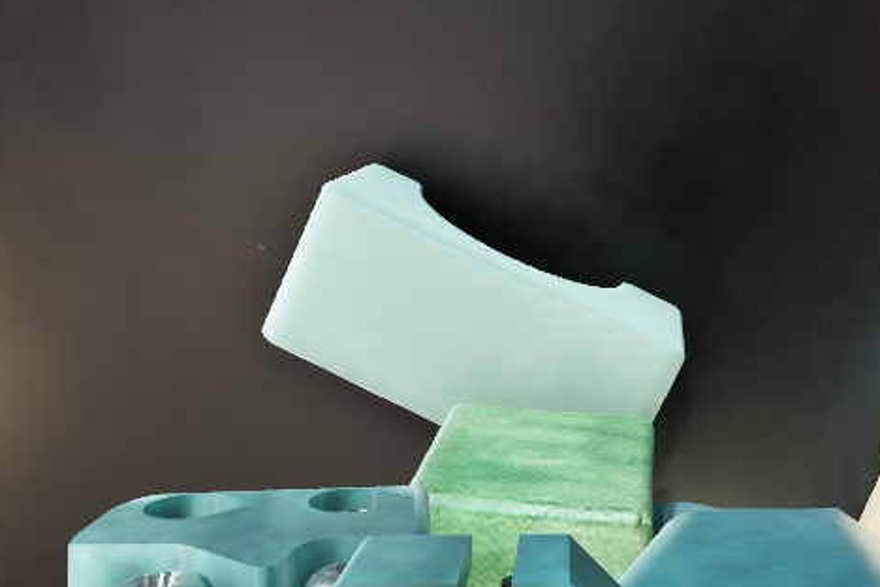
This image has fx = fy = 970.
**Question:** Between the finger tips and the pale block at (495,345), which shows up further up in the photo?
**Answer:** the pale block at (495,345)

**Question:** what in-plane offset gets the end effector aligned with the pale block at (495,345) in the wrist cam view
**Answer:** left: 0.3 inches / up: 1.0 inches

